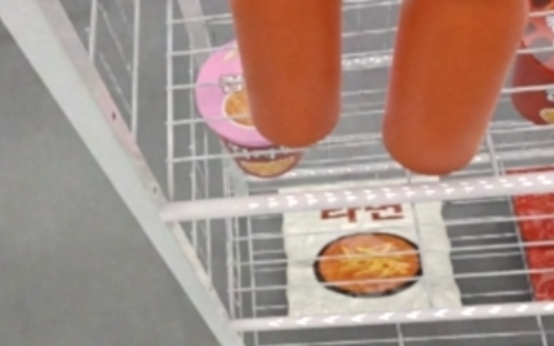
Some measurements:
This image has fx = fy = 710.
### Find the distance between the bottle @ (440,23) and the camera. Answer in centimetres.
26.7 centimetres.

### camera to the orange red container @ (305,11) distance pls
Answer in centimetres.
28.1 centimetres.

### Tell me by how much point (185,206) is farther from the camera than point (453,37). Answer in centimetres.
9.7 centimetres.

### camera to point (357,162) distance pls
Answer in centimetres.
102.5 centimetres.

### Which one is closer to the lens, point (45,257) or point (374,265), in this image?
Point (374,265).

### So is point (439,42) further from the camera than 10 centimetres, would you say? True or false?
True.

### If I'm looking through this camera, how far away is point (550,80), in centimetres?
59.6 centimetres.

### Distance, point (374,265) to the bottle @ (440,23), in centimetres?
61.2 centimetres.

